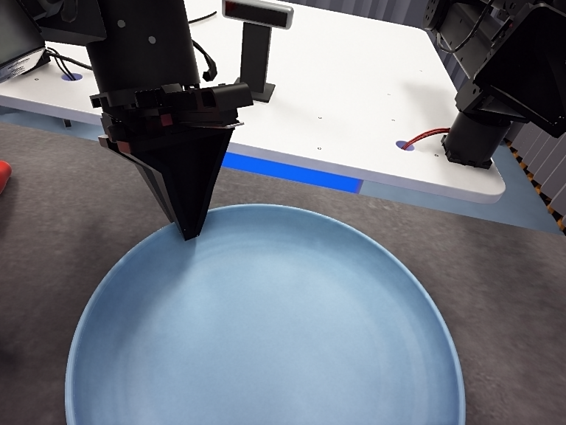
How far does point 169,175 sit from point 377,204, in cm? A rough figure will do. 24
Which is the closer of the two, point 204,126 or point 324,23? point 204,126
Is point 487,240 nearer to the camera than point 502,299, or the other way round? point 502,299
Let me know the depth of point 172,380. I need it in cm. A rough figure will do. 19
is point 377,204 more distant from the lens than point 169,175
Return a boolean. true
